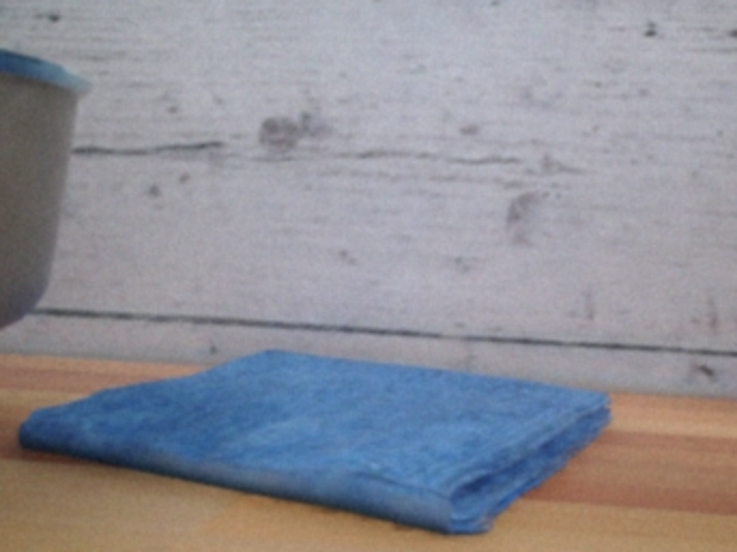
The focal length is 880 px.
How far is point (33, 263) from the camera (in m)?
0.15
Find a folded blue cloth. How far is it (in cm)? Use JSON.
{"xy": [411, 469], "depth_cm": 15.4}
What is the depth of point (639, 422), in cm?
23.1
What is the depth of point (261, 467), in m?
0.16
